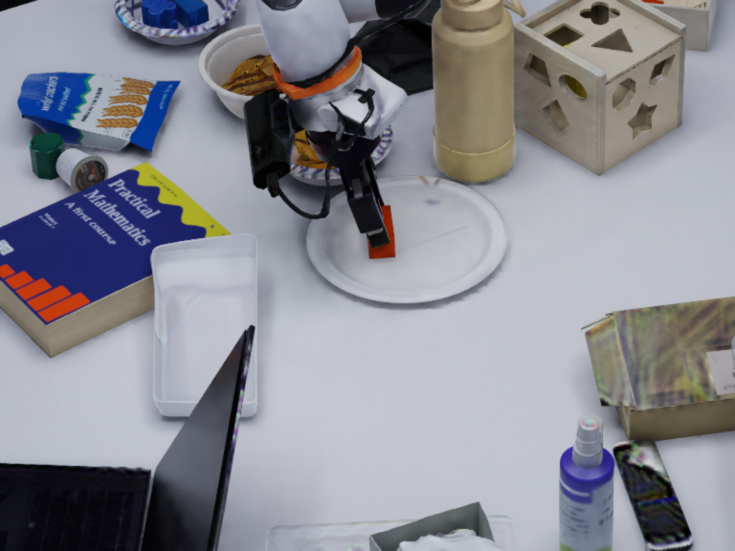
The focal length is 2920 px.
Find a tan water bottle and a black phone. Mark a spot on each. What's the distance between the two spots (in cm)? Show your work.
Tan water bottle: at (476, 132), depth ≈ 326.7 cm
Black phone: at (653, 515), depth ≈ 288.5 cm
Difference across the image ≈ 42.8 cm
Depth difference = 326.7 − 288.5 = 38.2 cm
Total distance = √(difference across the image² + depth difference²) = √(42.8² + 38.2²) = 57.4 cm
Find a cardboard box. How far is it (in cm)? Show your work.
Location: (672, 352)
Edges: (657, 306), (673, 438)
Apparent size = √((673 − 657)² + (438 − 306)²) = 133 px
Physical size ≈ 14.0 cm
Depth = focal length × physical size / apparent size = 2920 × 14.0 / 133 = 307.4 cm
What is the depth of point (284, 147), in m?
3.079
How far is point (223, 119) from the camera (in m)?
3.428
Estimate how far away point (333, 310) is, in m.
3.156
